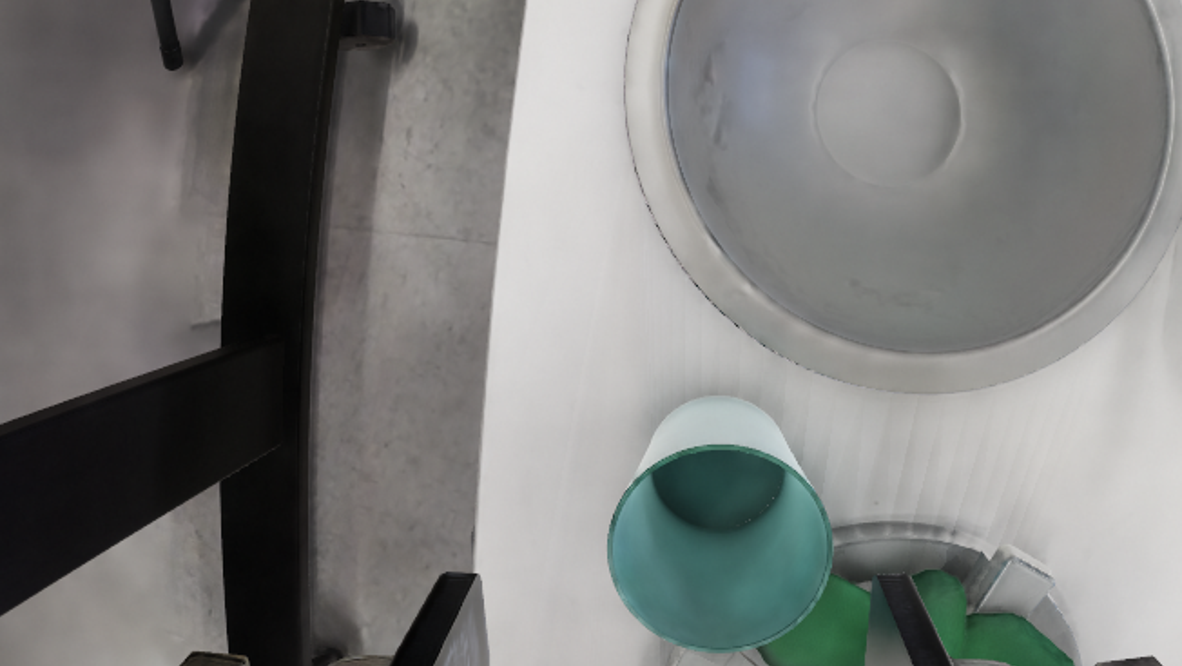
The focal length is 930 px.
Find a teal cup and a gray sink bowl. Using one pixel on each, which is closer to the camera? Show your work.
Teal cup: pixel (722, 503), depth ≈ 25.4 cm
Gray sink bowl: pixel (854, 146), depth ≈ 30.4 cm
Compare the depths: 25.4 < 30.4
Closer: teal cup
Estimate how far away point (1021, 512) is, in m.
0.26
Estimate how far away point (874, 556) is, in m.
0.25
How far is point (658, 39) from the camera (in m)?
0.24
